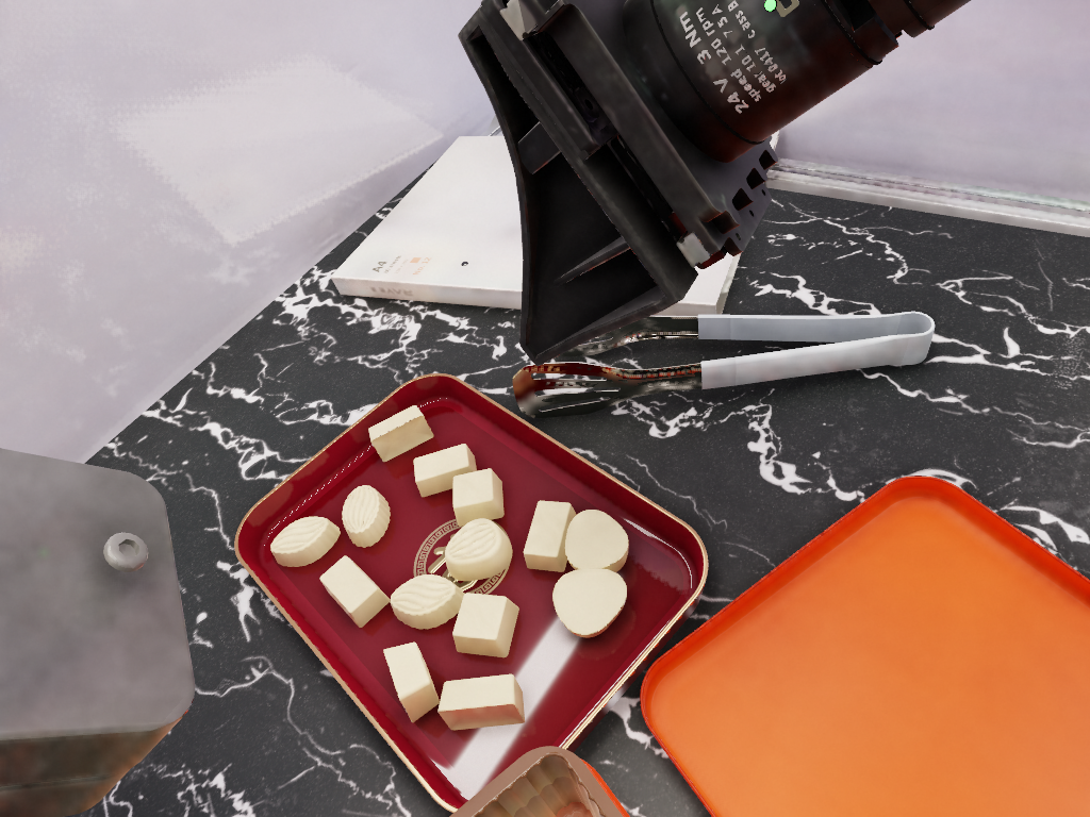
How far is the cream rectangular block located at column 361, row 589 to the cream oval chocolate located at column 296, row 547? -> 6 cm
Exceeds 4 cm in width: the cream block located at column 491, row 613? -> no
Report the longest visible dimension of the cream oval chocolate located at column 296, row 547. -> 4 cm
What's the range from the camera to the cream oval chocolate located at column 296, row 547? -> 42 cm
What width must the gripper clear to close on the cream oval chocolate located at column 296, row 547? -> 3 cm
